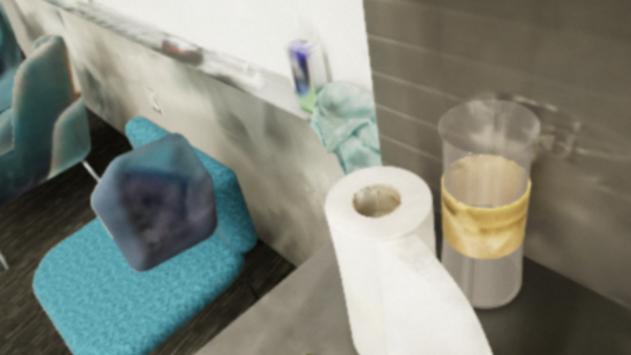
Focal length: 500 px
**Question:** Determine whether the clear container @ (490, 136) is positioned farther from the camera than the white paper towel roll @ (384, 224).
**Answer:** yes

**Question:** Distance of the blue chair @ (127, 298) from the lens?
**Answer:** 1.207 meters

**Question:** The point at (309, 308) vs the point at (256, 153): is the first one farther from the camera?
**Answer:** no

**Question:** How far back from the lens is the point at (609, 167)?
**Answer:** 0.471 meters

**Question:** the depth at the point at (249, 229)?
**Answer:** 1.255 meters

**Question:** For my depth test, please say which of the point at (444, 288) and the point at (130, 164) is the farther object.
**Answer:** the point at (130, 164)

**Question:** What is the true 3D distance from the blue chair @ (127, 298) to the white paper towel roll @ (384, 224)?
**Answer:** 0.985 meters

**Question:** Please tell me the depth of the point at (228, 37) as seen from the camera.
**Answer:** 1.166 meters

